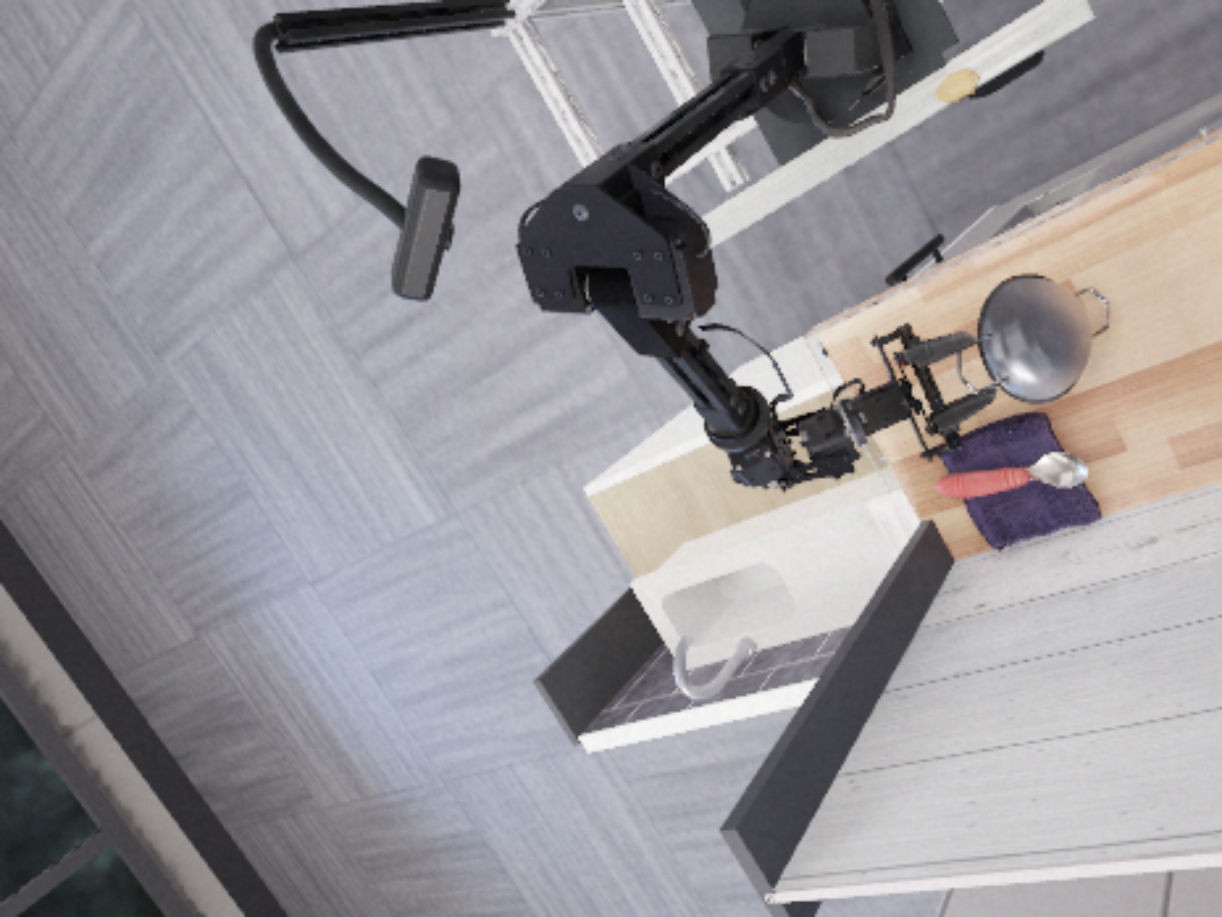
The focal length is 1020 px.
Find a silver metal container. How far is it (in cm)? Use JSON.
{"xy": [1049, 324], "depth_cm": 72.8}
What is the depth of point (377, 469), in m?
2.220
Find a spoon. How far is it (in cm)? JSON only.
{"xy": [1068, 466], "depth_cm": 85.2}
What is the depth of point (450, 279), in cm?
189.9
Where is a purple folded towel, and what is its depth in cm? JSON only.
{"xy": [1039, 508], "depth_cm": 88.3}
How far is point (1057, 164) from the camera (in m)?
1.343
